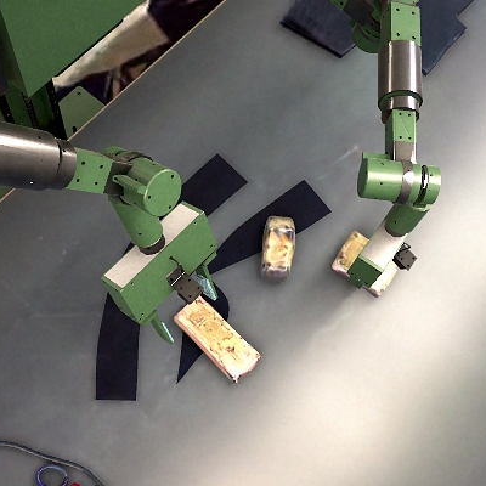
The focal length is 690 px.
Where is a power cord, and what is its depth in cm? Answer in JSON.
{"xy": [15, 446], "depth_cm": 106.0}
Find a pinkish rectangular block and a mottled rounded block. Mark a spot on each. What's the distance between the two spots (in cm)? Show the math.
Pinkish rectangular block: pixel (204, 328), depth ≈ 110.9 cm
Mottled rounded block: pixel (276, 263), depth ≈ 114.5 cm
Gap across the image ≈ 16.1 cm
Depth gap = 114.5 − 110.9 = 3.6 cm
Distance = √(gap across the image² + depth gap²) = √(16.1² + 3.6²) = 16.5 cm
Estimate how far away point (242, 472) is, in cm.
105.1
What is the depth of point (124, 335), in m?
1.133
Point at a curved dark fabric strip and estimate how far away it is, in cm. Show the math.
Location: (120, 369)
Edges: (97, 345), (138, 348)
Apparent size = √((138 − 97)² + (348 − 345)²) = 41 px
Physical size ≈ 6.8 cm
Depth = focal length × physical size ÷ apparent size = 690 × 6.8 ÷ 41 = 114.4 cm
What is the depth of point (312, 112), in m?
1.310
